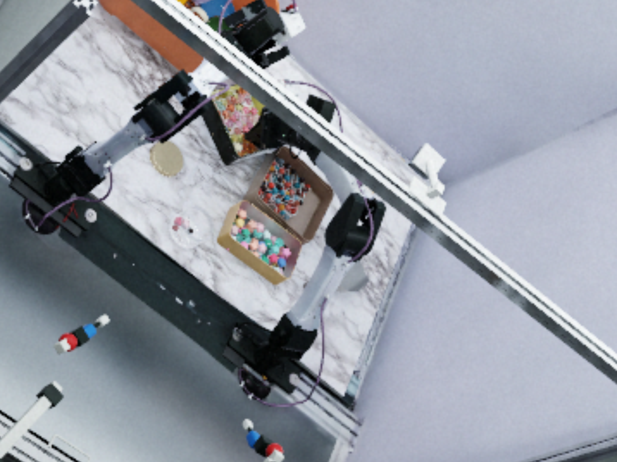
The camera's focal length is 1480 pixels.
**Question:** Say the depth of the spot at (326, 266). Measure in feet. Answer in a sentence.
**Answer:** It's about 10.5 feet away.

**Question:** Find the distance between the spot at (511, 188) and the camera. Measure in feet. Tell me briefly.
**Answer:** Estimated at 12.1 feet.

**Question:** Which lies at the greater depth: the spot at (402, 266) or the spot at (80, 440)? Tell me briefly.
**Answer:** Looks like the spot at (402, 266).

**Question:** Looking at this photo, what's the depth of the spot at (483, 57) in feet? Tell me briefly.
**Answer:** Maybe 11.7 feet.

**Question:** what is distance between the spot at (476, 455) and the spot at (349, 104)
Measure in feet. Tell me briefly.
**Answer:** About 3.8 feet apart.

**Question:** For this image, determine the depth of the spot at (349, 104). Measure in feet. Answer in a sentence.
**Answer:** Its depth is about 12.6 feet.

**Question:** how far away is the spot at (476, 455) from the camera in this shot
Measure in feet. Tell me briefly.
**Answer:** Estimated at 9.9 feet.

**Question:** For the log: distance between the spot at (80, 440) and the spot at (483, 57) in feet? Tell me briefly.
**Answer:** Somewhere around 4.4 feet.

